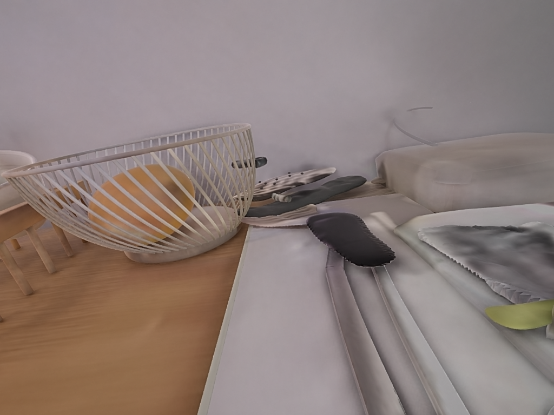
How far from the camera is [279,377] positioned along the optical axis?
0.373ft

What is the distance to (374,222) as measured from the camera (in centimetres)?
25.3

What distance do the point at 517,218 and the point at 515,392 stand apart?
0.175 metres

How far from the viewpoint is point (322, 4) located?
0.345 metres

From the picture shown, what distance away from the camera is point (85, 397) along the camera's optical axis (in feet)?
0.426

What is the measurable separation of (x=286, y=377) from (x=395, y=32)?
1.511ft

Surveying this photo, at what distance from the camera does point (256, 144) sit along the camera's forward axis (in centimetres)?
40.6

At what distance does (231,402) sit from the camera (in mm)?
106

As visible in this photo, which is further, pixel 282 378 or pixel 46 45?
pixel 46 45

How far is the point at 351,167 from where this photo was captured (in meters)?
0.428

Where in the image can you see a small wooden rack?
(26, 221)

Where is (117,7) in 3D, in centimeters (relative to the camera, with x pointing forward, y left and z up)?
(33.5, 22.4, 28.0)

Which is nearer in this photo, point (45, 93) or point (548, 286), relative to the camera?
point (548, 286)

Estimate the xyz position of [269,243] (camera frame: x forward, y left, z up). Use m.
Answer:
(0.239, 0.007, -0.037)

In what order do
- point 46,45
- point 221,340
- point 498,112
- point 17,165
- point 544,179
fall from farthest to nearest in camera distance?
1. point 498,112
2. point 46,45
3. point 17,165
4. point 544,179
5. point 221,340

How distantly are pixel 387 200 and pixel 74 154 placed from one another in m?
0.406

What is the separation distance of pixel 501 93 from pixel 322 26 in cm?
32.0

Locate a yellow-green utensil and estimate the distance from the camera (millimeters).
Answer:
(518, 320), 104 millimeters

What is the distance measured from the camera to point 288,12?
0.347 m

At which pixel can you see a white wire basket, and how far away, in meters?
(184, 240), 0.270 meters
